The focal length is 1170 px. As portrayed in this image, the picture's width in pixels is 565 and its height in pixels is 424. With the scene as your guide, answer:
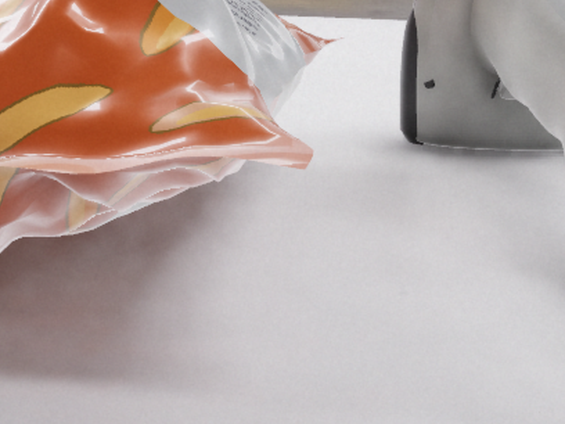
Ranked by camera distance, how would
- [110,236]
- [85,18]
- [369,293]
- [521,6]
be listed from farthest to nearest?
[521,6] → [110,236] → [369,293] → [85,18]

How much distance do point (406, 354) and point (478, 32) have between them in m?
0.150

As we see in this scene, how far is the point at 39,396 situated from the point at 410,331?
75 mm

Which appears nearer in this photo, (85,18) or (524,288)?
(85,18)

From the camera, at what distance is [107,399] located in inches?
7.64

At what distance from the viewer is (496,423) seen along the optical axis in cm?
19.3

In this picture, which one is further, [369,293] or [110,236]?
[110,236]

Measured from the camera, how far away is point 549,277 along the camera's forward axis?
26.4 centimetres

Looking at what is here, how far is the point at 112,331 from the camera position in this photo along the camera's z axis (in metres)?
0.223

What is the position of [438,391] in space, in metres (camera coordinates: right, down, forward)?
(0.027, 0.031, 0.204)

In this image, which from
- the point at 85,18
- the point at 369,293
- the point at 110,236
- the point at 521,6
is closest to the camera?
the point at 85,18

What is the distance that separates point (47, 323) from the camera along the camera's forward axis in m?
0.225

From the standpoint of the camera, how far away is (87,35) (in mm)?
199

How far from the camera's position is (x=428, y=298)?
0.248 metres

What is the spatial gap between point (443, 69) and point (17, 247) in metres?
0.152

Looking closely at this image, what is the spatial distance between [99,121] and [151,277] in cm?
7.3

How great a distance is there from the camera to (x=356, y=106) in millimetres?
449

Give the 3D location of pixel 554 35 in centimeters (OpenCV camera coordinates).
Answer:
(6.3, -4.1, 27.6)

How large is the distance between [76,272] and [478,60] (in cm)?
15.5

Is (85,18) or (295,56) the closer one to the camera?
(85,18)

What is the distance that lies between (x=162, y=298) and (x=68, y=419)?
58mm

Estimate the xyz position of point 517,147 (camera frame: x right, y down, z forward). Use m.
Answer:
(0.074, -0.020, 0.376)

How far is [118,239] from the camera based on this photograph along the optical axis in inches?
10.96
